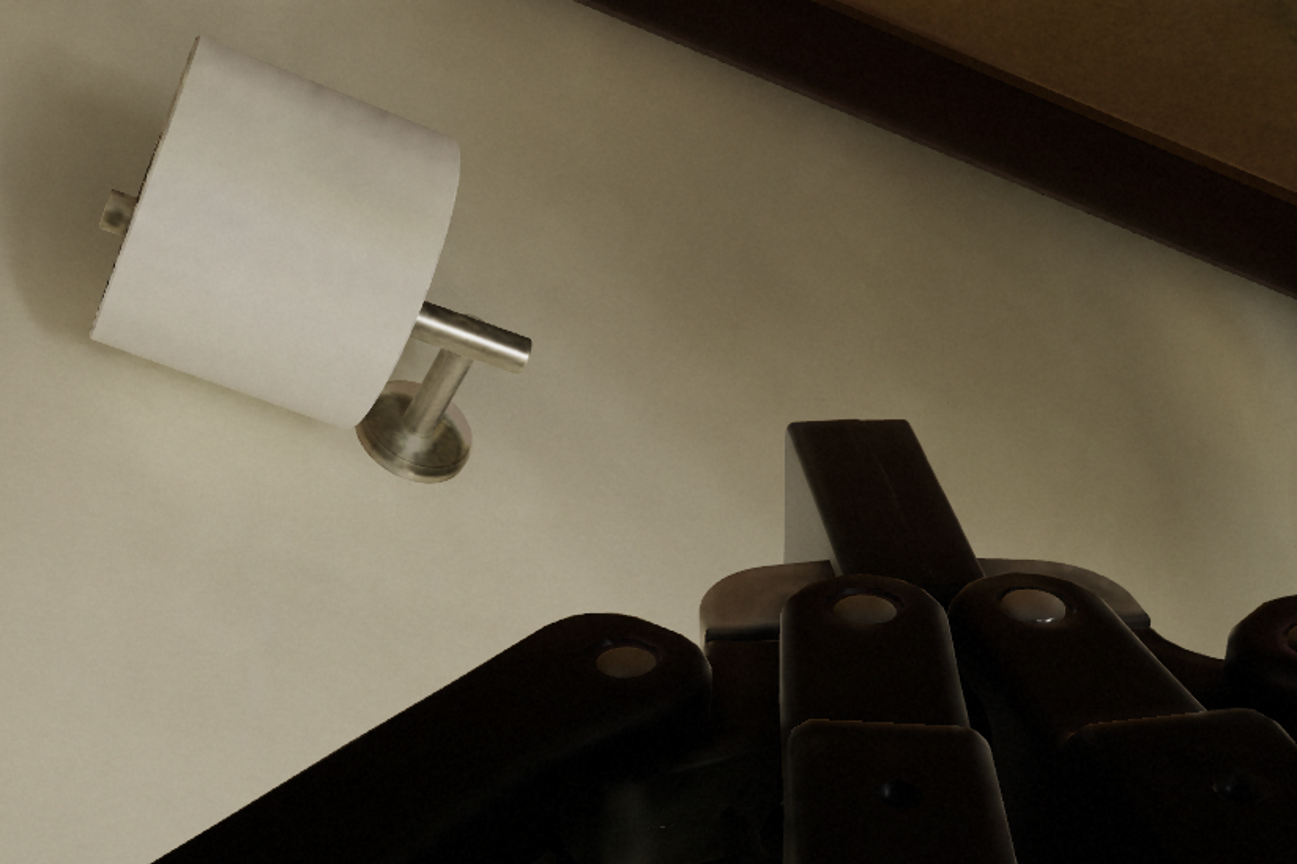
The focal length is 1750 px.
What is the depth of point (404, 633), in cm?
65.5
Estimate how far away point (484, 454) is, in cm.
73.3
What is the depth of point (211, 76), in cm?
60.9
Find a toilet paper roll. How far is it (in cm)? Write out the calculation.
Position in the image: (265, 230)
Endpoints: (230, 389), (337, 90)
Span in the image = √((337 - 230)² + (389 - 90)²) = 318 px
Actual span ≈ 11.5 cm
Distance = focal length × actual span / span in the image = 1750 × 11.5 / 318 = 63.3 cm
